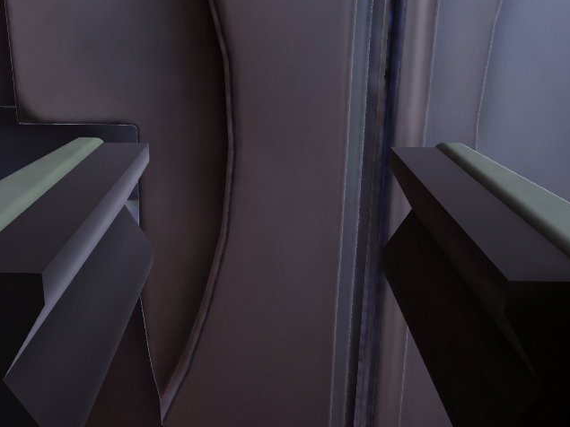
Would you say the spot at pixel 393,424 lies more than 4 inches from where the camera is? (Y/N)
Y

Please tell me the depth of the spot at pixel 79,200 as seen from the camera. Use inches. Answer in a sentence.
The distance from the camera to the spot at pixel 79,200 is 2.7 inches.

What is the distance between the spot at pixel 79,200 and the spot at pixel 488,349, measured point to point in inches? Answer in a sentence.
The spot at pixel 79,200 and the spot at pixel 488,349 are 1.9 inches apart.

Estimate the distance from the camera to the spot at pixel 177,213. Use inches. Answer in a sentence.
The depth of the spot at pixel 177,213 is 5.7 inches.

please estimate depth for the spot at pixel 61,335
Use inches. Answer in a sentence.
The image puts the spot at pixel 61,335 at a depth of 2.6 inches.

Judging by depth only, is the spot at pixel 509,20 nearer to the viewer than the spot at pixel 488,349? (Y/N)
N

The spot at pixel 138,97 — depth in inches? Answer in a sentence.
The range from the camera to the spot at pixel 138,97 is 5.3 inches.

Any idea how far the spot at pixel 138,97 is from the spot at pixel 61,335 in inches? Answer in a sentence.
Measured in 3D, the distance from the spot at pixel 138,97 to the spot at pixel 61,335 is 3.2 inches.

